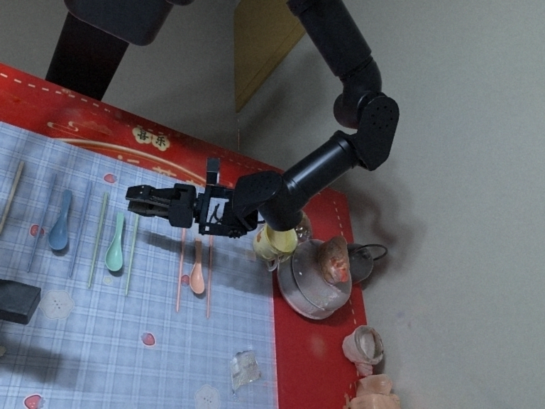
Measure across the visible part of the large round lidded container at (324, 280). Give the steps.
Physical size ≈ 19.0 cm
Endpoints: (297, 247), (344, 303)
Apparent size = sqrt((344 - 297)^2 + (303 - 247)^2) = 73 px
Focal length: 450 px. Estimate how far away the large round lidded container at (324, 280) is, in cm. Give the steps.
Distance from the camera = focal length * physical size / apparent size = 450 * 19.0 / 73 = 117.1 cm
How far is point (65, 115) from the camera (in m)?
1.065
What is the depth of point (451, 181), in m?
1.227
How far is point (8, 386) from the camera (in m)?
0.752
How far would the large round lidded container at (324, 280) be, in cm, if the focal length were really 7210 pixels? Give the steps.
Distance from the camera = focal length * physical size / apparent size = 7210 * 19.0 / 73 = 1876.6 cm
